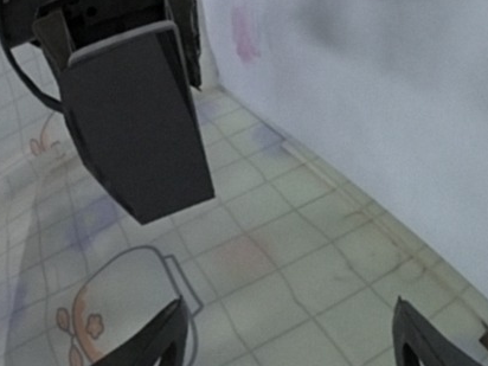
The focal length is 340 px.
(1) The distance from the gripper fingertips to the point at (306, 23) is what? (in millimetres)
Solution: Around 326 mm.
(2) The distance from the gripper fingertips to the point at (303, 124) is what? (in millimetres)
Solution: Around 347 mm.
(3) The distance from the gripper fingertips to the point at (282, 81) is what? (in millimetres)
Solution: Around 376 mm.
